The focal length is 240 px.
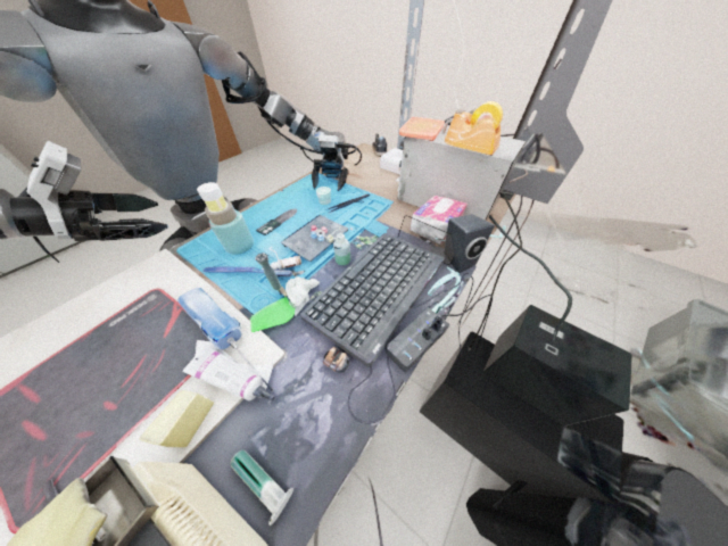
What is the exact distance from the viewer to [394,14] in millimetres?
1517

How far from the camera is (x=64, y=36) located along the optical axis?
1.057 feet

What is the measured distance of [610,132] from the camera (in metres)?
1.287

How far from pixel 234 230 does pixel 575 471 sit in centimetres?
90.2

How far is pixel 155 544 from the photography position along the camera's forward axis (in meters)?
0.182

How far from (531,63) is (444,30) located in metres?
0.554

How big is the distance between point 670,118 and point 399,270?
174.7cm

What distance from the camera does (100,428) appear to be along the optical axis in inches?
11.74

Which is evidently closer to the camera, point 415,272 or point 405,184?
point 415,272

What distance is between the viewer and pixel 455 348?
44.69 inches

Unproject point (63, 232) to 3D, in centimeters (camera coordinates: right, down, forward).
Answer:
(-39.5, -5.3, 30.9)

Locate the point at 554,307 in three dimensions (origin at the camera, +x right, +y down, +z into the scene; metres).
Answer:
(1.038, 0.189, 1.282)

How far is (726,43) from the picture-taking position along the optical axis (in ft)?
3.137

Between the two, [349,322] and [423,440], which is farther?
[423,440]

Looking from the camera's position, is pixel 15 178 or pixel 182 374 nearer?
pixel 182 374

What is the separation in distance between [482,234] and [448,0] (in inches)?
69.09

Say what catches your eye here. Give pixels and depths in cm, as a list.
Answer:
- grey metal box [471, 174]: 49.1 cm
- black keyboard [363, 309]: 40.1 cm

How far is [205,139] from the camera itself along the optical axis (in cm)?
51.4
